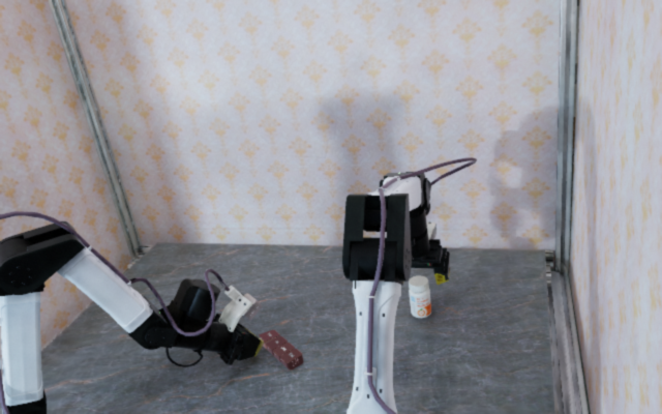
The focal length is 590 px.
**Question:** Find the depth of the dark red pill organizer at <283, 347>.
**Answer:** It's roughly 1.19 m from the lens.

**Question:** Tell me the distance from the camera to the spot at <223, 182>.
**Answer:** I'd say 1.62 m.

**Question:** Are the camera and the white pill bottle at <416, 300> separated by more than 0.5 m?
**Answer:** Yes

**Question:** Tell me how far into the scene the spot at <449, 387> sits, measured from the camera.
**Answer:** That's 1.06 m.

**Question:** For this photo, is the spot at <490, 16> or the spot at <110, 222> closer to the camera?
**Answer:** That would be the spot at <490, 16>.

